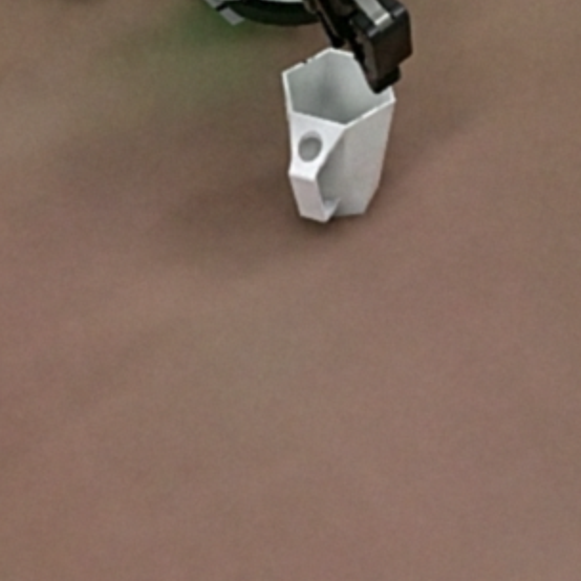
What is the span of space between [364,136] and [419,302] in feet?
0.417

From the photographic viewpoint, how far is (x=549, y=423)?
2.666 ft

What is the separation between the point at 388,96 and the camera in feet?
2.884

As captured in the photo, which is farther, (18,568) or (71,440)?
(71,440)

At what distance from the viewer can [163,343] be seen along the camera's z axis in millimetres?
867

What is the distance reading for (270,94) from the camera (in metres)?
1.040

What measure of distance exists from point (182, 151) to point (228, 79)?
0.097 metres

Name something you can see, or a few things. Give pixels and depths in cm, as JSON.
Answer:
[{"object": "white cup", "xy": [346, 163], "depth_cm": 88.8}]

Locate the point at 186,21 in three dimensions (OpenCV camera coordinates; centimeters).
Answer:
(-9.6, -24.5, 111.0)

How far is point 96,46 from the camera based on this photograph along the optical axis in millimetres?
1091

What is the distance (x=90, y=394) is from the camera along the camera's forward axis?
83.9 cm

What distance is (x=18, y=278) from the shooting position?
2.993ft

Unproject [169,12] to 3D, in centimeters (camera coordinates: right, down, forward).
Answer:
(-11.2, -25.6, 112.0)

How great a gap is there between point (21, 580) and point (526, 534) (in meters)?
0.320

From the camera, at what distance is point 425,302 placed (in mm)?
884

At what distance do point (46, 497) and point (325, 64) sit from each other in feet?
1.255
